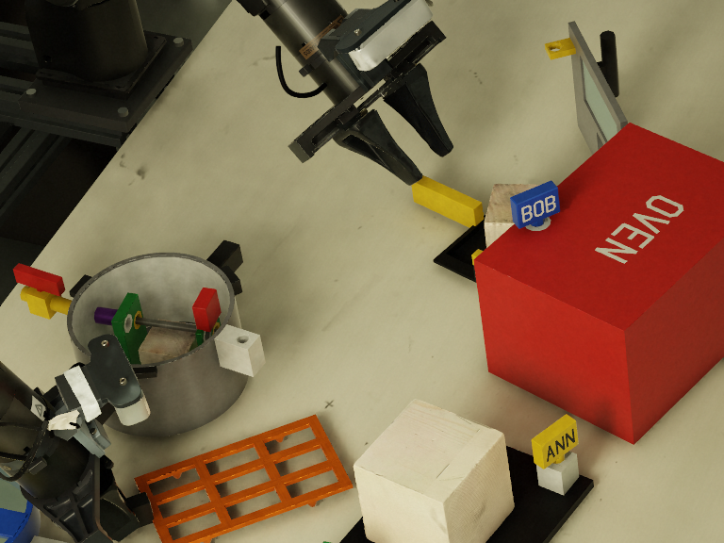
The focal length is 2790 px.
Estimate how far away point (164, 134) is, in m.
2.448
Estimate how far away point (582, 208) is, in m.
2.121
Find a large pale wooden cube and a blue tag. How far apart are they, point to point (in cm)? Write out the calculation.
Large pale wooden cube: at (457, 461), depth ≈ 198.1 cm
Blue tag: at (536, 210), depth ≈ 210.1 cm
Gap in the image plane ≈ 19.2 cm
Depth gap = 210.1 - 198.1 = 12.0 cm
Total distance = √(gap in the image plane² + depth gap²) = √(19.2² + 12.0²) = 22.6 cm
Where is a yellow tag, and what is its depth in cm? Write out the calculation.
Location: (547, 440)
Edges: (533, 459), (576, 428)
Size in the image = √((576 - 533)² + (459 - 428)²) = 53 px
Real size ≈ 3.9 cm
Distance = focal length × real size / size in the image = 2790 × 3.9 / 53 = 205.3 cm
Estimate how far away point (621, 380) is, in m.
2.053
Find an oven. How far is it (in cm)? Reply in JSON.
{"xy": [611, 340], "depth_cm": 203.2}
